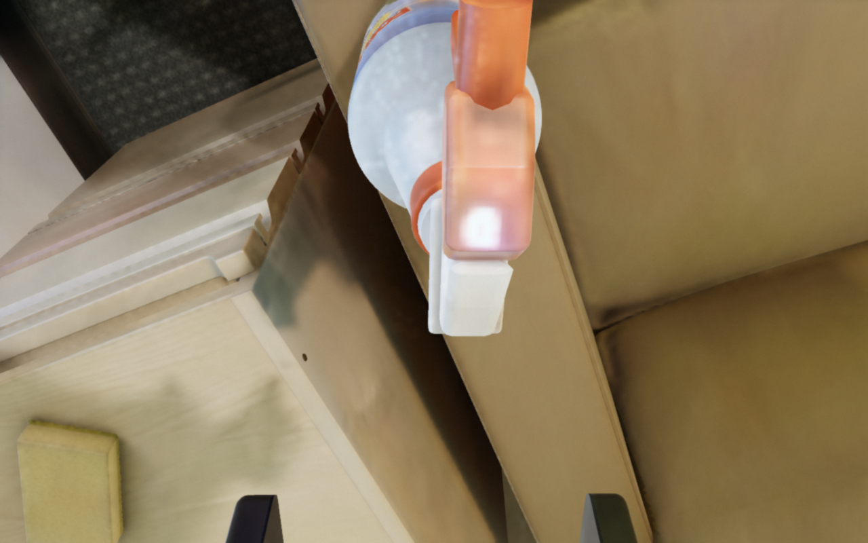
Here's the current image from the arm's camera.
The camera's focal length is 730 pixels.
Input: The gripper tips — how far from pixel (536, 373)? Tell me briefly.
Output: It's 17.2 in.
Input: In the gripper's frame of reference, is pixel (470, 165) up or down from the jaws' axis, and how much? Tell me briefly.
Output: Estimate: 2.3 in up.
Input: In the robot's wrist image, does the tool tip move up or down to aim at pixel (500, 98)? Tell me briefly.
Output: Shift up, then it points at pixel (500, 98).
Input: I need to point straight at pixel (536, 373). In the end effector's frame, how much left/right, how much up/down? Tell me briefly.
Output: Move the gripper 3.2 in right and 9.1 in down.
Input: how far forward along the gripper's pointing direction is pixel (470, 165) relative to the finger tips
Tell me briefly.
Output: Pixel (470, 165): 1.5 in.
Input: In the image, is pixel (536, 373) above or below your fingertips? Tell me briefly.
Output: In the image, pixel (536, 373) is above the fingertips.
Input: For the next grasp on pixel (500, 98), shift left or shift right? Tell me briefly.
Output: The answer is right.
